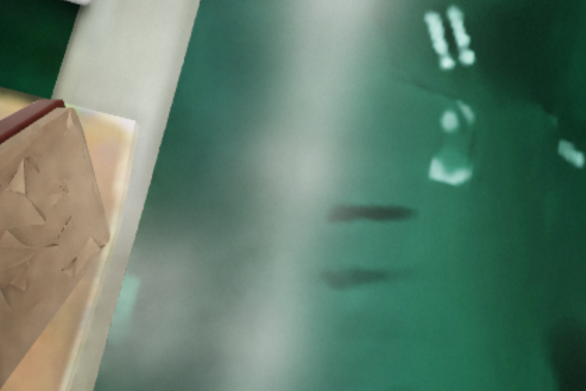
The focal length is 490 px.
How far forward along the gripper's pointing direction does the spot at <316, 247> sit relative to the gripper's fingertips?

About 0.106 meters.

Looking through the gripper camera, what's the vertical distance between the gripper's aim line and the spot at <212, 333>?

Down 0.114 meters.

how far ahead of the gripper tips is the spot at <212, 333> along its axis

About 0.080 meters.

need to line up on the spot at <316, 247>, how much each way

Left 0.013 meters; down 0.092 meters.

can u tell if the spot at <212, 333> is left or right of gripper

Left.

